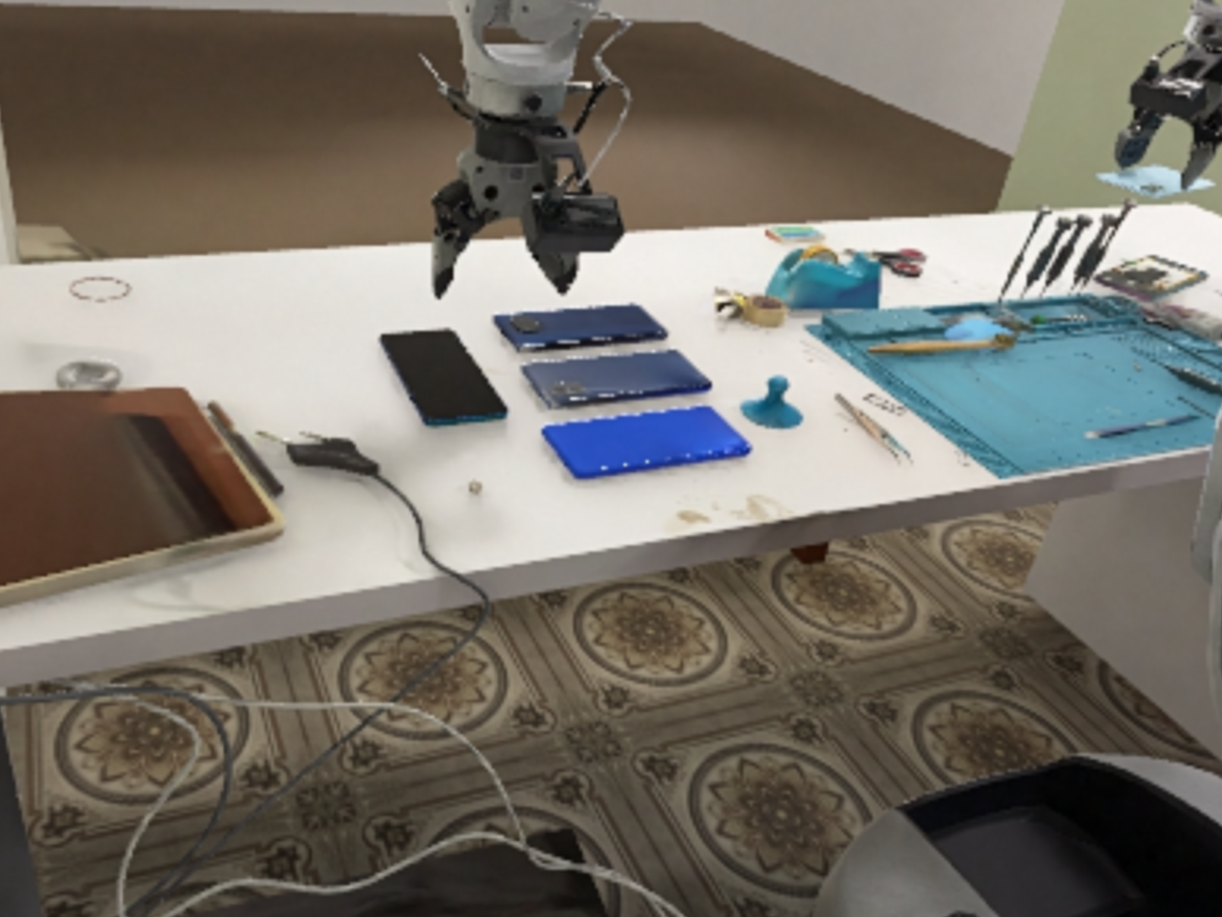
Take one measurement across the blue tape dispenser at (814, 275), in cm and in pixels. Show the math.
True span ≈ 11.9 cm
Edges: (772, 274), (881, 278)
Span in pixels = sqrt((881 - 772)^2 + (278 - 274)^2) = 109 px
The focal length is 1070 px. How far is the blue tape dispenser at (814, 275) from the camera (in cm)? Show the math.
Distance = focal length * true span / span in pixels = 1070 * 11.9 / 109 = 116.8 cm
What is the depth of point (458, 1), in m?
0.749
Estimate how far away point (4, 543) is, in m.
0.681
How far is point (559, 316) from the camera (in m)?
1.067
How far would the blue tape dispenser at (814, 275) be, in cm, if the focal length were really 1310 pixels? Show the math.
Distance = focal length * true span / span in pixels = 1310 * 11.9 / 109 = 143.0 cm
